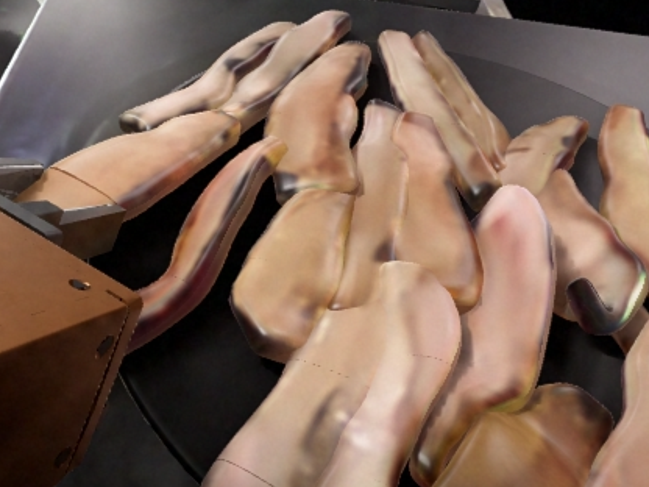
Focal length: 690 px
From the lens, the spot at [312, 44] is about 14.3 inches away.
Looking at the spot at [484, 49] and the meat strip @ [529, 272], the camera sits closer to the meat strip @ [529, 272].
The spot at [383, 97] appears at a camera distance of 14.4 inches.
The meat strip @ [529, 272] and the spot at [484, 49] sit about 8.8 inches from each other.
Between the spot at [80, 230] and the spot at [284, 273], the one that lies farther from the camera is the spot at [284, 273].
The camera is separated from the spot at [354, 328] by 9.2 inches.
